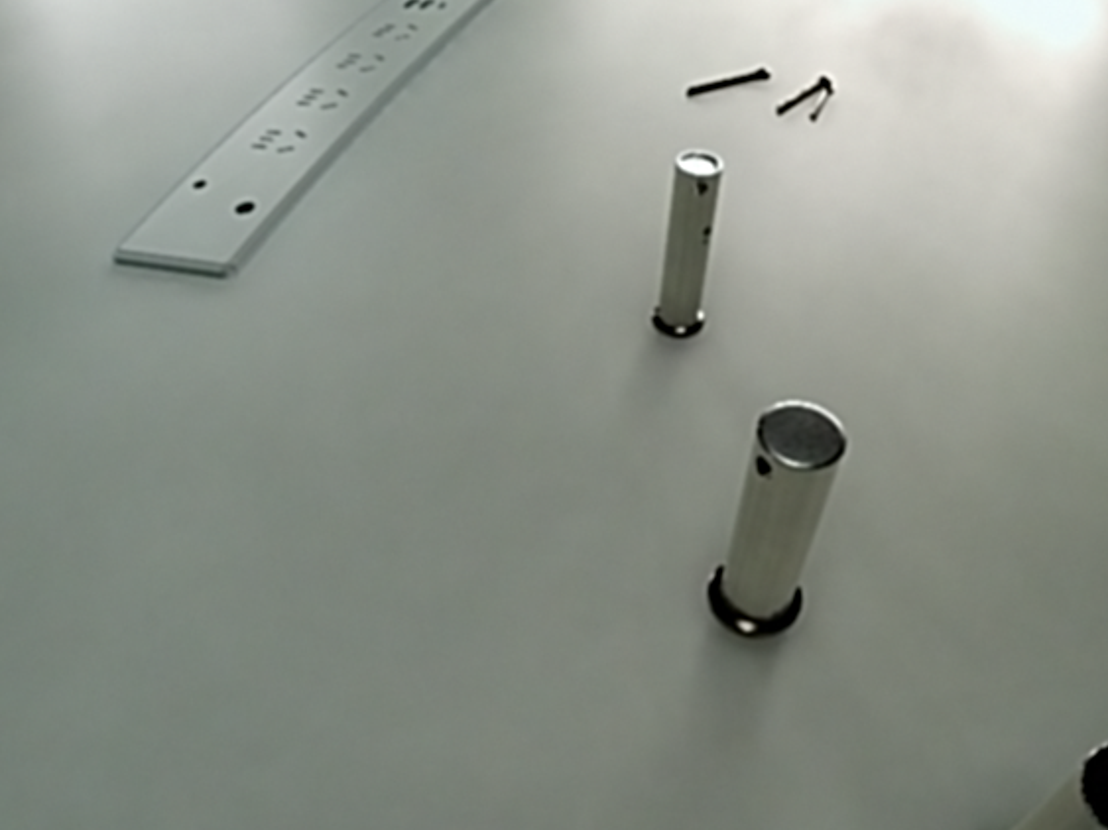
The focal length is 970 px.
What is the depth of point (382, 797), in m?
0.21
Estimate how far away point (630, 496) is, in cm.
27.7
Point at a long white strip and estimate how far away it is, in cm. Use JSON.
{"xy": [250, 203], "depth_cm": 34.1}
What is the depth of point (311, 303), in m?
0.31
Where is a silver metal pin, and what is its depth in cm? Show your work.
Pixel: (778, 506)
Opposite edges: (738, 509), (816, 533)
Size in pixels = sqrt((816 - 738)**2 + (533 - 509)**2) = 82 px
True size ~ 1.9 cm
Depth = focal length * true size / size in pixels = 970 * 1.9 / 82 = 22.5 cm
